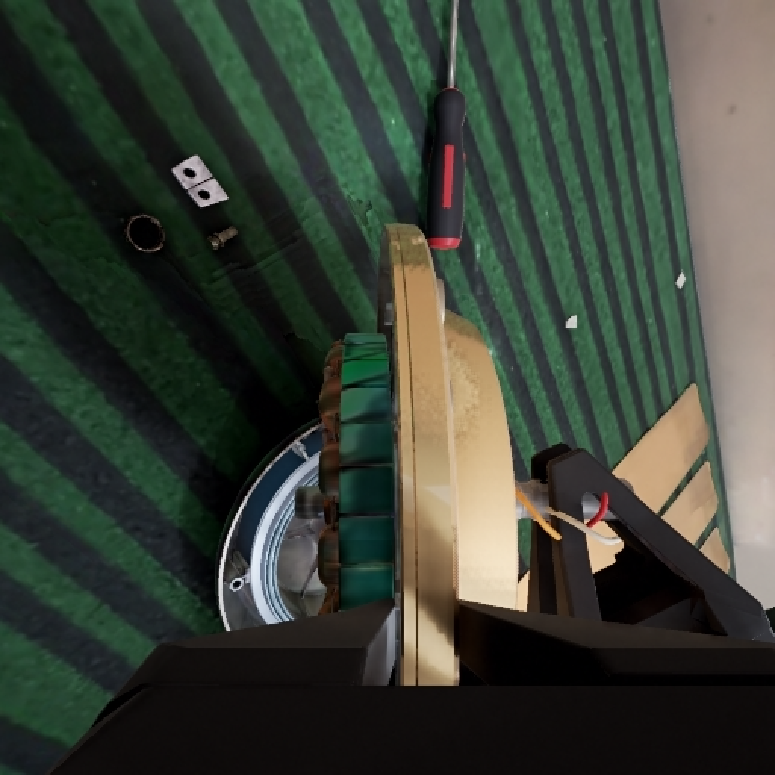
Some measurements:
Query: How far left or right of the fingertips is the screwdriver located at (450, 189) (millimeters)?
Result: 37 to the right
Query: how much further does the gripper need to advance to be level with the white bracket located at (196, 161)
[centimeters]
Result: 16.8
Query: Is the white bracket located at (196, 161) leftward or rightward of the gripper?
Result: left
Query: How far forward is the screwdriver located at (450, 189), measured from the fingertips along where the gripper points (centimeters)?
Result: 24.6
